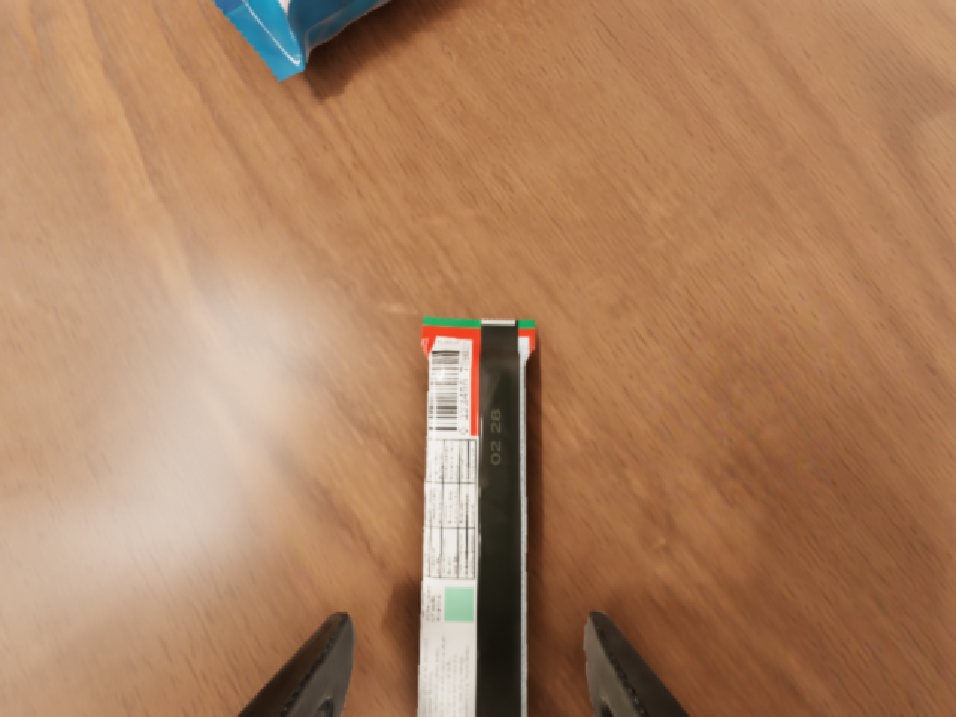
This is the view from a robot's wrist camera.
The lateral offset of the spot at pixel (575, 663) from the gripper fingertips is 3.1 centimetres right.
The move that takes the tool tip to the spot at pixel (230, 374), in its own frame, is 7.8 centimetres left, 5.7 centimetres up and 3.8 centimetres forward.
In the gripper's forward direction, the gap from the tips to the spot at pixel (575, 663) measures 0.7 centimetres.
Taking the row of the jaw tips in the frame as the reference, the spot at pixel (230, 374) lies above it.
